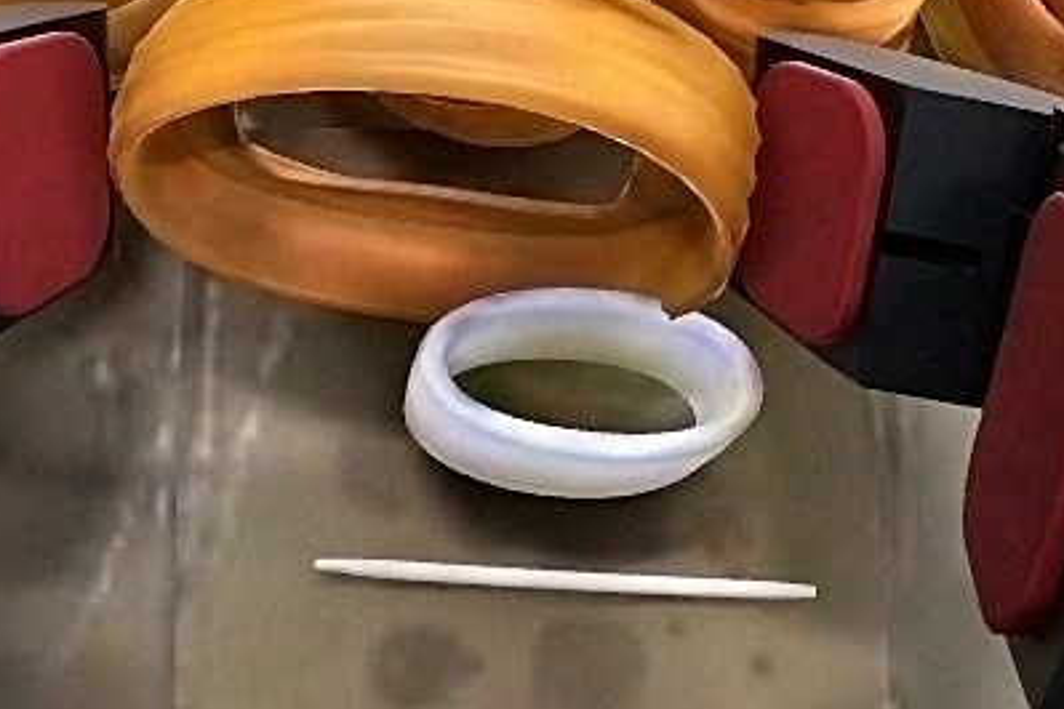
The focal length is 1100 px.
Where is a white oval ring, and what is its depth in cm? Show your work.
Location: (601, 422)
Endpoints: (405, 393), (762, 393)
Size in the image = 762 − 405 = 357 px
Actual size ≈ 5.3 cm
Distance = focal length × actual size / size in the image = 1100 × 5.3 / 357 = 16.3 cm
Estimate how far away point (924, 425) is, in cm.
18.9
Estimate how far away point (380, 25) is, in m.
0.12
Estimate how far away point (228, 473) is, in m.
0.17
